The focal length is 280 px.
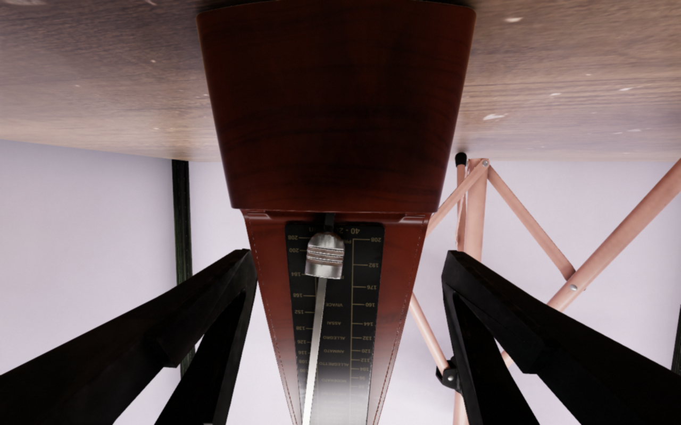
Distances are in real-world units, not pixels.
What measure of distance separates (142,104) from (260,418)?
929 millimetres

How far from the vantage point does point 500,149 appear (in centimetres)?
41.7

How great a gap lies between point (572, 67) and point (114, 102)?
0.907ft

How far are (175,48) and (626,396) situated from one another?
0.163 meters

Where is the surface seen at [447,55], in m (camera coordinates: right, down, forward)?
(0.033, -0.048, 0.086)

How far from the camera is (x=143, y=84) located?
162 millimetres

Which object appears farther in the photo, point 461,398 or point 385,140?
point 461,398

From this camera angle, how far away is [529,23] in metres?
0.095

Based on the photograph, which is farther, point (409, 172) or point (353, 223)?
point (353, 223)

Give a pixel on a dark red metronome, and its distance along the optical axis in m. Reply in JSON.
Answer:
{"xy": [312, 116], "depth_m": 0.089}

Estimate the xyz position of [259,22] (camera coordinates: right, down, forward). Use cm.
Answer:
(-2.4, -5.7, 8.4)

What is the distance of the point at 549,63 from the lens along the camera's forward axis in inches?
4.94

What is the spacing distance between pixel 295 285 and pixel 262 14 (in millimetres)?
100

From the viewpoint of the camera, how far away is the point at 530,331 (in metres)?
0.052

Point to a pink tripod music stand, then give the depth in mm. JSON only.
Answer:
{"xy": [642, 216], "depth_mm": 205}

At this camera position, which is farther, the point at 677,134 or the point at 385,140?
the point at 677,134

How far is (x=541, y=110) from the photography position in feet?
0.663

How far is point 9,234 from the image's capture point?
17.55 inches

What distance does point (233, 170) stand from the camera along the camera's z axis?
0.326ft
